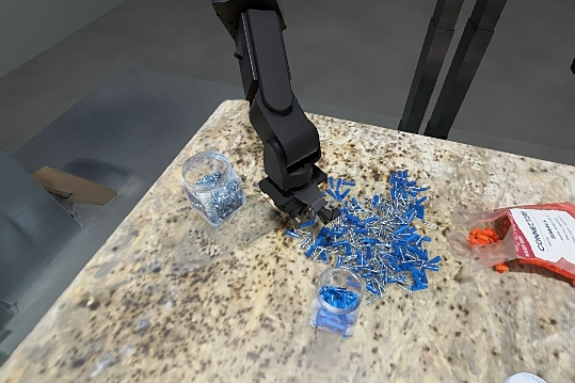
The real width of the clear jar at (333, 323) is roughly 2.6 inches.
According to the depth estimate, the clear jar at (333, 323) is 18.0 inches from the camera.
